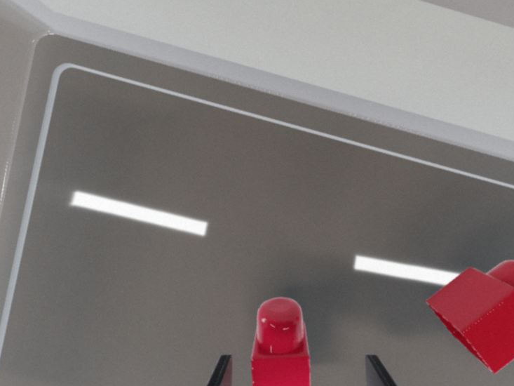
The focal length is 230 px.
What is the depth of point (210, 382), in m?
0.102
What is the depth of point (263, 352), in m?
0.125
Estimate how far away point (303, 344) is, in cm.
13.0
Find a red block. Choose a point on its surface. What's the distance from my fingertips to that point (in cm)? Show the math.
Where the fingertips would meet: pixel (297, 363), depth ≈ 13.3 cm
Red block: pixel (283, 321), depth ≈ 12.5 cm
Ahead = object depth - fingertip depth = 12.5 - 13.3 = -0.8 cm
Right of the fingertips ≈ -0.8 cm
Down from the fingertips ≈ -2.9 cm
Distance = √(ahead² + right² + down²) = √((-0.8)² + (-0.8)² + (-2.9)²) = 3.1 cm
